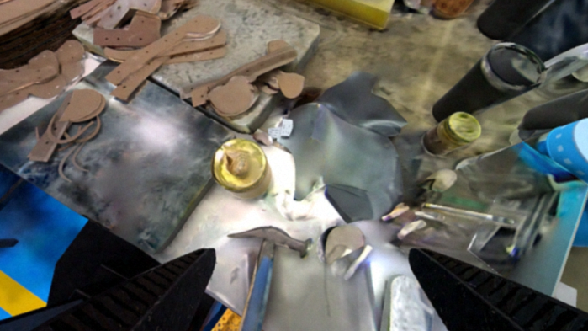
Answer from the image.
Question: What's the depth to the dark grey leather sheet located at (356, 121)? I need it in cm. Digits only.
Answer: 39.3

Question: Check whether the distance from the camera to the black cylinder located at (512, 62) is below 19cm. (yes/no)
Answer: No.

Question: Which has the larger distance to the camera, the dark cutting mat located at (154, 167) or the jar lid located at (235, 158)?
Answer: dark cutting mat

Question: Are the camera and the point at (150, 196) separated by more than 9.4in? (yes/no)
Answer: Yes.

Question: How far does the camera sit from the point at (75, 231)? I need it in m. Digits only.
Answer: 1.012

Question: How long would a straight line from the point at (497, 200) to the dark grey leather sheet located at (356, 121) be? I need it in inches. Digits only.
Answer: 11.2

